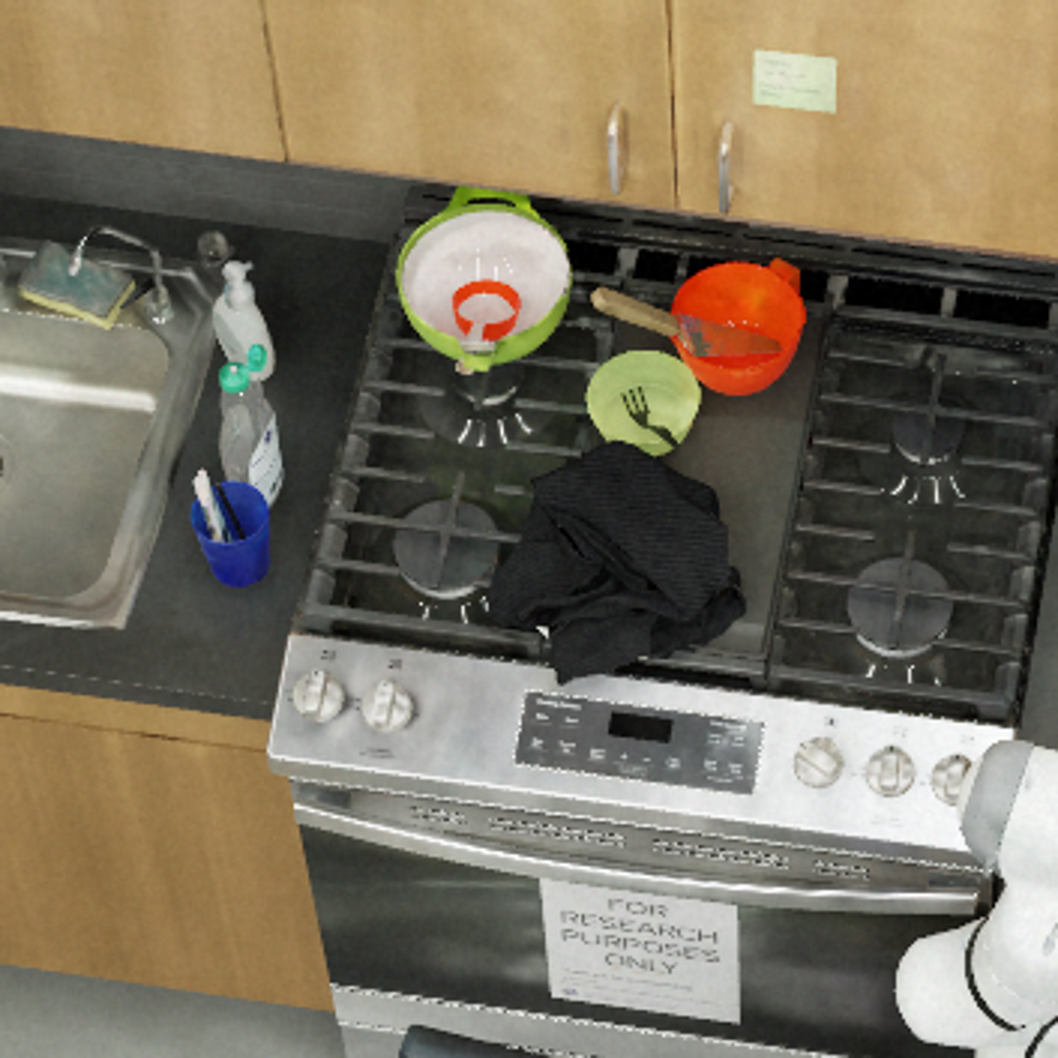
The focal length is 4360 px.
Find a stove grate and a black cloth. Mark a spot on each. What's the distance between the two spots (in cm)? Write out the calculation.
Stove grate: at (331, 546), depth ~ 454.8 cm
Black cloth: at (603, 570), depth ~ 447.3 cm
Difference in the image plane ~ 29.0 cm
Depth difference = 454.8 - 447.3 = 7.5 cm
Straight-line distance = sqrt(difference in the image plane**2 + depth difference**2) = sqrt(29.0**2 + 7.5**2) = 30.0 cm
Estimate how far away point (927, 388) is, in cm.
473.1
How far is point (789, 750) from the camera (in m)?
4.439
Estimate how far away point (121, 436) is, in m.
4.888
